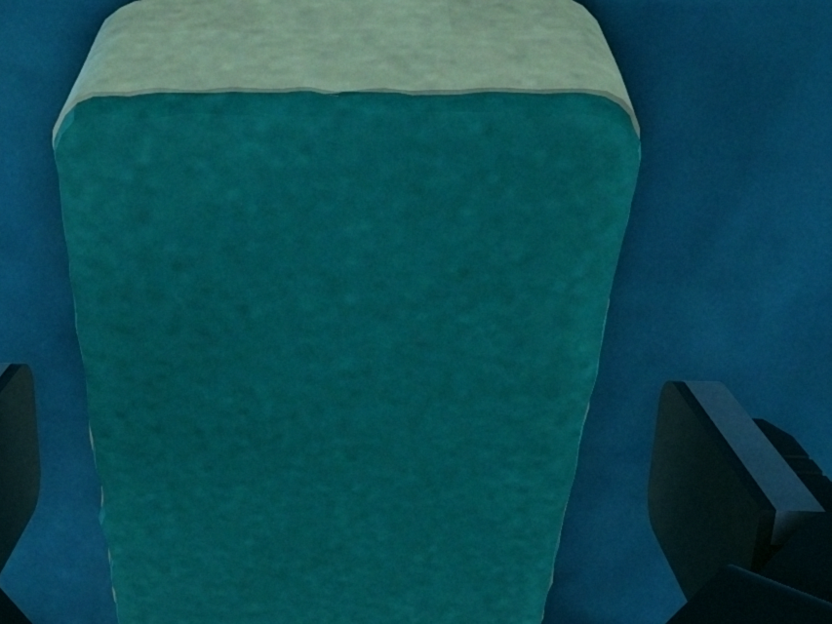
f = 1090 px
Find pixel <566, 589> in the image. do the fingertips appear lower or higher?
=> The fingertips are higher in the image.
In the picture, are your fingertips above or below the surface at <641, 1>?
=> In the picture, the fingertips are below the surface at <641, 1>.
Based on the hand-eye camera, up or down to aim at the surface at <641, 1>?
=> Shift up.
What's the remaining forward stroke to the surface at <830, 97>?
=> The surface at <830, 97> is 10 mm ahead.
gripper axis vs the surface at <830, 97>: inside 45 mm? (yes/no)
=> No.
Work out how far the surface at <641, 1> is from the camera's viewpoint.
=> Its depth is about 141 mm.
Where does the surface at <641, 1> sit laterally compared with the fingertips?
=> Maybe 38 mm to the right.
